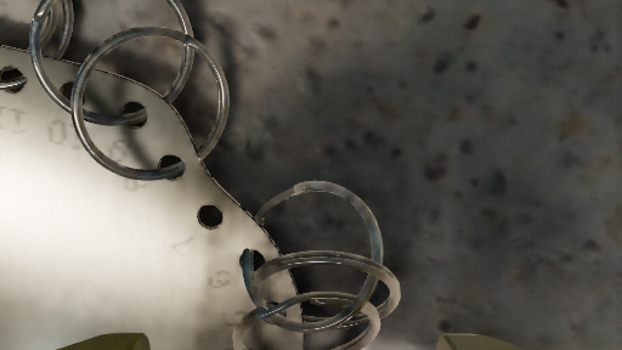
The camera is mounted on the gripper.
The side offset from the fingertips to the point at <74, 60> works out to 0.03 metres to the left.
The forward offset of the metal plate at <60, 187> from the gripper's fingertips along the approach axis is 0.02 metres.
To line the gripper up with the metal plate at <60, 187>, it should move 0.04 metres to the left and 0.02 metres up.
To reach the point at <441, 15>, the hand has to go right.
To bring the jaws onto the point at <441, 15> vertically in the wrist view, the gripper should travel 0.04 metres up.
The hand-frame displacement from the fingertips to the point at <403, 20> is 0.02 metres to the right, 0.04 metres up and 0.02 metres forward.
